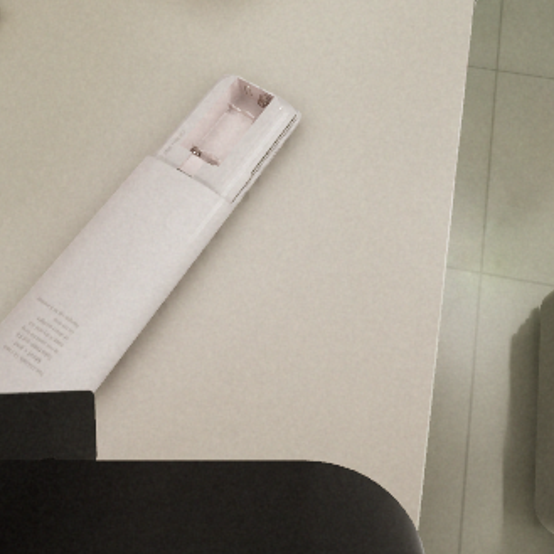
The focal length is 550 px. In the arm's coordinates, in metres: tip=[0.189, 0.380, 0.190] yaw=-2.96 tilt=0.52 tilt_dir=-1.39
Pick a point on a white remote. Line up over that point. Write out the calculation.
White remote: at (155, 236)
Spot straight below the gripper: (331, 447)
Error right in the image ≈ -0.075 m
Error up in the image ≈ 0.081 m
Image right, in the arm's axes = (cos(yaw), sin(yaw)) = (cos(-2.96), sin(-2.96)) = (-0.984, -0.181)
Image up, in the arm's axes = (-sin(yaw), cos(yaw)) = (0.181, -0.984)
Move = error right × image right + error up × image up = -0.075 × (-0.984, -0.181) + 0.081 × (0.181, -0.984) = (0.088, -0.066) m
New position = tip + move = (0.189, 0.380) + (0.088, -0.066) = (0.277, 0.314) m
Distance to move = √(0.088² + (-0.066)²) = 0.110 m
Lined up already (within 0.02 m)? 0.110 ≥ 0.02, so no
